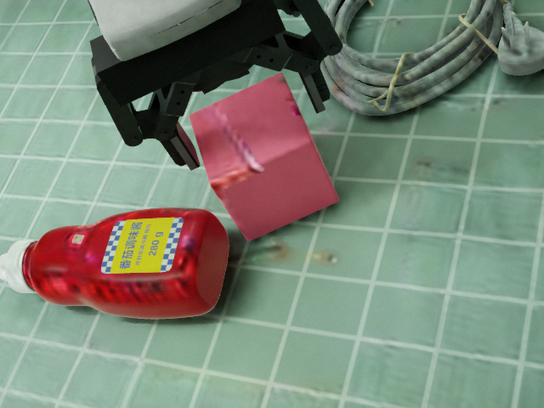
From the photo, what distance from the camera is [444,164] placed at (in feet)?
1.900

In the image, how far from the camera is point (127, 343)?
582mm

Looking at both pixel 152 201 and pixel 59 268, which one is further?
pixel 152 201

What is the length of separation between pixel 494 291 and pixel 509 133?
0.122m

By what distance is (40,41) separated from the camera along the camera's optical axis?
813 millimetres

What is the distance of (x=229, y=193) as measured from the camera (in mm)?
551

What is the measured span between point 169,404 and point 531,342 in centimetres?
22.9

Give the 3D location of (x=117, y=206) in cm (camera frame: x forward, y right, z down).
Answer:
(65.8, -12.0, 0.2)

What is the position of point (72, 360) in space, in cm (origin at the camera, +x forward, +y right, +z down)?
(58.8, -13.9, 10.9)

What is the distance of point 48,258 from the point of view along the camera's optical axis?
58.7 centimetres

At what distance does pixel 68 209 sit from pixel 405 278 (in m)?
0.284

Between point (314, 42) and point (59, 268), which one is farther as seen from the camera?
point (59, 268)

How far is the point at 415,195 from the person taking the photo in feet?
1.875

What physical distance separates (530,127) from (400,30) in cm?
14.4

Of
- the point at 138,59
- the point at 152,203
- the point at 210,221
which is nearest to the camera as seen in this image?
the point at 138,59

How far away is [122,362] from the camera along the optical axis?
0.574 meters

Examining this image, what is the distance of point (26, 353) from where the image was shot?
605mm
